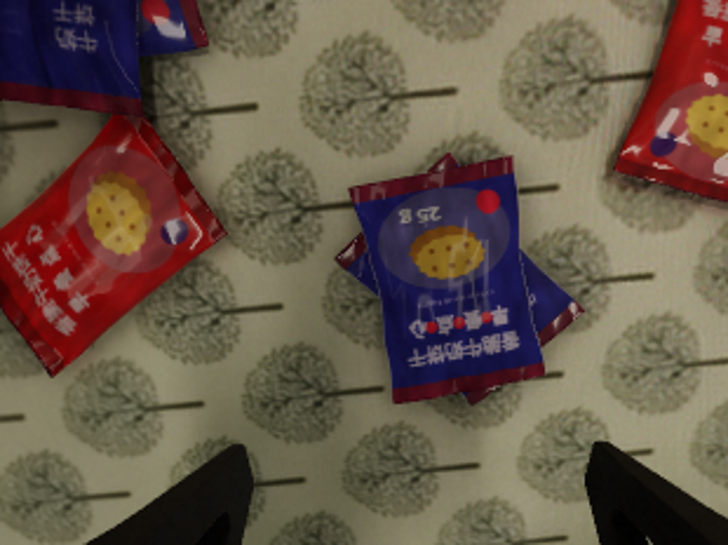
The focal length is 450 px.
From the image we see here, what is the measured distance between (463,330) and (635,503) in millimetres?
110

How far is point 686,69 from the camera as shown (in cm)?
18.5

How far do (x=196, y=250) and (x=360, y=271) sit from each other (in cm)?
7.4

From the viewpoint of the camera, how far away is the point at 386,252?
0.189 m

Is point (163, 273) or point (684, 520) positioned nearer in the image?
point (684, 520)

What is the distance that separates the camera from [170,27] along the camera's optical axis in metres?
0.212

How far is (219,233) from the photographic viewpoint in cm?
21.4

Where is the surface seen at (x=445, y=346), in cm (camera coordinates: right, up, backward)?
(3.7, -3.4, -18.7)

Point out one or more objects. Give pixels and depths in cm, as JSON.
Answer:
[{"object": "blue cookie packet", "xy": [473, 339], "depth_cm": 18.5}]

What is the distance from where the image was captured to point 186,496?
0.081 meters

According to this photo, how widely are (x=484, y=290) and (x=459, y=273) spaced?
13 millimetres

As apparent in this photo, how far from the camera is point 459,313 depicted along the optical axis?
184 millimetres

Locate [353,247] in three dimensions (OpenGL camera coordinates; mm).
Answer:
(-2, 8, -210)

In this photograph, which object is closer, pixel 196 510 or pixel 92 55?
pixel 196 510

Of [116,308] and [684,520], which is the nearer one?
[684,520]

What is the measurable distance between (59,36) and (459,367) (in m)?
0.203

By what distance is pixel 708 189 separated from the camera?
0.621 ft

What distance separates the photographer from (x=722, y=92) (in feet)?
0.599
